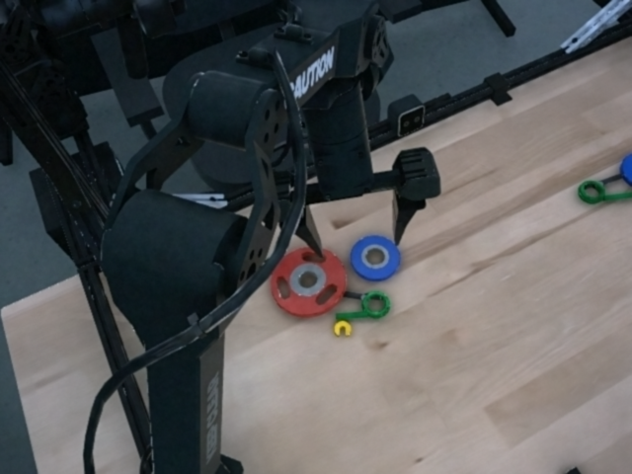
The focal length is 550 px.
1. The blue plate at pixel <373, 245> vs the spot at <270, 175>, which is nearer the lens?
The spot at <270, 175> sits closer.
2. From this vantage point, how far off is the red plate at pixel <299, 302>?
Looks like 0.677m.
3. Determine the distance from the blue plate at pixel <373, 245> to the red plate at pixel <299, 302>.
It comes to 0.124m.
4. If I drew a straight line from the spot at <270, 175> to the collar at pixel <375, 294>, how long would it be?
roughly 0.391m
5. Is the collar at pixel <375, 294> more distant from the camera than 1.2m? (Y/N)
N
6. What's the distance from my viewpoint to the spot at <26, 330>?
Roughly 0.692m.
